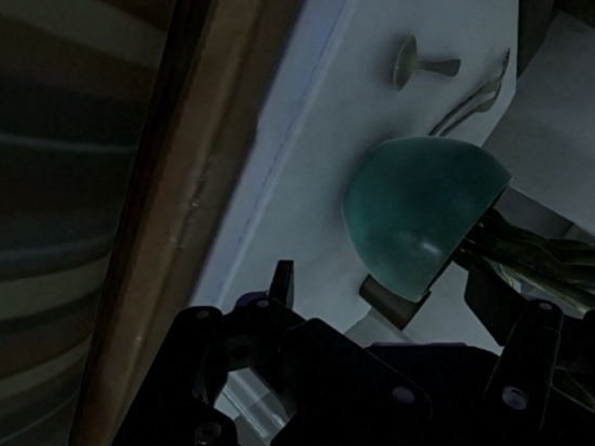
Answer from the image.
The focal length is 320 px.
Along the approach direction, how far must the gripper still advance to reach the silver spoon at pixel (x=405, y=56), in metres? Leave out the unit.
0.100
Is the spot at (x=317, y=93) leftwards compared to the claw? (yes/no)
Yes.
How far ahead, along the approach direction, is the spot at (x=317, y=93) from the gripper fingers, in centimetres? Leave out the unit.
4.5
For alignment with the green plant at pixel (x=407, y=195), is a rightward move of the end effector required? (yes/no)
Yes.
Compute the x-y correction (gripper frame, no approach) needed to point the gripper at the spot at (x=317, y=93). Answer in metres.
left by 0.030, then up by 0.086
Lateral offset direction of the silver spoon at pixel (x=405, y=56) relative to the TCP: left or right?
right
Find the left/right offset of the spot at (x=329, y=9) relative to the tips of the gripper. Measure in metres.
left by 0.023
